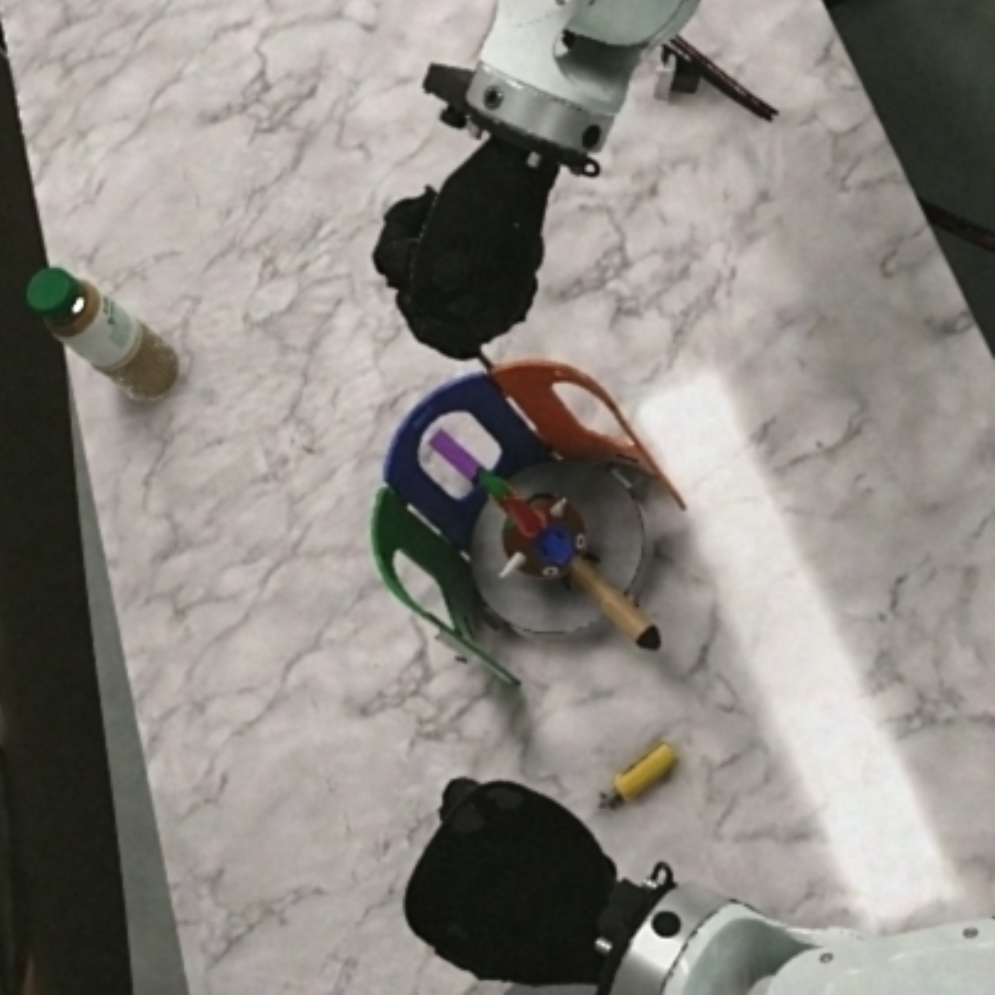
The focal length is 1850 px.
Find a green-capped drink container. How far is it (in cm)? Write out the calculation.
Location: (124, 359)
Endpoints: (82, 358), (123, 307)
Apparent span = sqrt((123 - 82)^2 + (358 - 307)^2) = 65 px
Real span ≈ 5.2 cm
Distance = focal length * real span / apparent span = 1850 * 5.2 / 65 = 148.0 cm
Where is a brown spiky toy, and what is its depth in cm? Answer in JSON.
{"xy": [558, 519], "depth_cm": 126.2}
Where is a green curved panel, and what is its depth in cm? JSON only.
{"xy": [396, 517], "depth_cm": 123.8}
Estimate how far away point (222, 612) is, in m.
1.447
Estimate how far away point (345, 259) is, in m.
1.534
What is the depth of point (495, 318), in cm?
102.9
